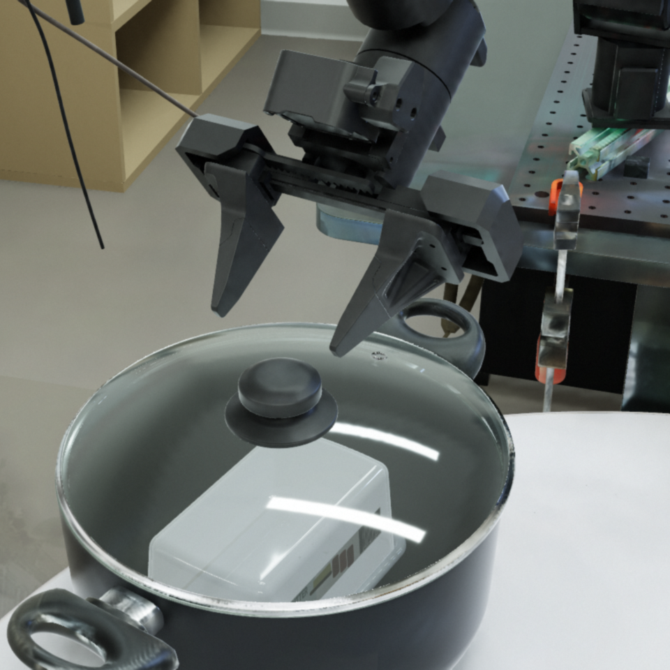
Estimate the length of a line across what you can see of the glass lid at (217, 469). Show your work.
Actual size ~ 24.4 cm
Edges: (55, 469), (515, 469)
Size in pixels = 515 - 55 = 460 px
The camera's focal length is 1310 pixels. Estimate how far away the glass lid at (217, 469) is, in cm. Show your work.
Distance from the camera = focal length * actual size / size in pixels = 1310 * 24.4 / 460 = 69.5 cm
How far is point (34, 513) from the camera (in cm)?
199.2
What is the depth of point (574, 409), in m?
2.183
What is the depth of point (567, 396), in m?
2.215
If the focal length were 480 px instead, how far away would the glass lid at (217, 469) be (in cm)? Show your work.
Distance from the camera = focal length * actual size / size in pixels = 480 * 24.4 / 460 = 25.5 cm
